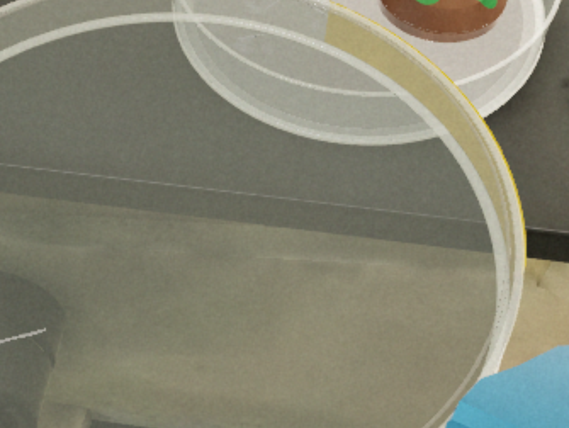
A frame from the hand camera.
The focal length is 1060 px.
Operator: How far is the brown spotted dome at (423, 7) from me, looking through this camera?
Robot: The range from the camera to the brown spotted dome at (423, 7) is 24.8 cm.
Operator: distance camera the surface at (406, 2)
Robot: In this image, the depth of the surface at (406, 2) is roughly 24.9 cm.
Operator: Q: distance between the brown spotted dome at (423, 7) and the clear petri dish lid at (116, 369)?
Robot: The 3D distance between the brown spotted dome at (423, 7) and the clear petri dish lid at (116, 369) comes to 14.6 cm.
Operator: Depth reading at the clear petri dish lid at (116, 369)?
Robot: The clear petri dish lid at (116, 369) sits 13.0 cm from the camera.
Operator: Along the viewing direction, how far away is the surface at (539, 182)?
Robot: From the lens, the surface at (539, 182) is about 23.7 cm away.
